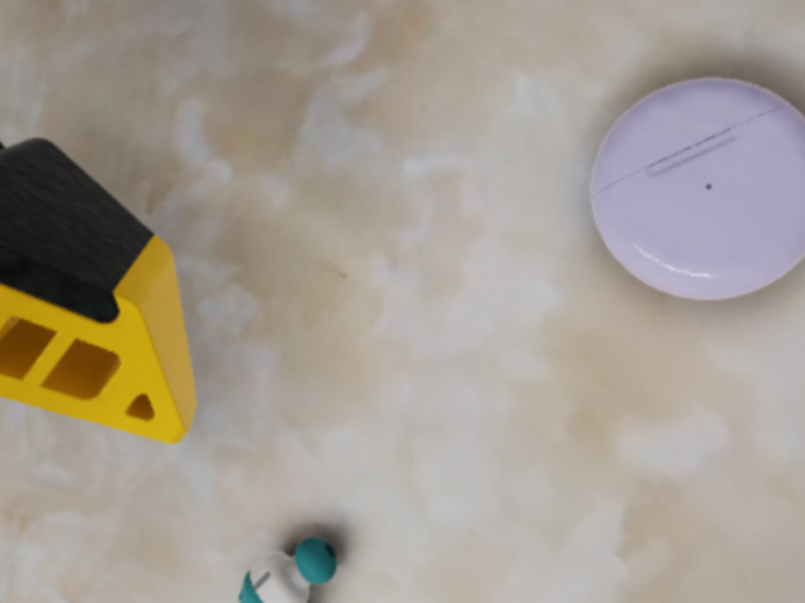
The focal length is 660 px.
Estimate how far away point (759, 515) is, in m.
0.152
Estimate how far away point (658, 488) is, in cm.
15.9
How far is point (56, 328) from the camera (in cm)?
11.2
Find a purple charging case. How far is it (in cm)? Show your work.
Location: (761, 173)
Endpoints: (628, 271), (792, 106)
Apparent size = sqrt((792 - 628)^2 + (271 - 106)^2) = 233 px
Physical size ≈ 4.9 cm
Depth = focal length * physical size / apparent size = 660 * 4.9 / 233 = 13.9 cm
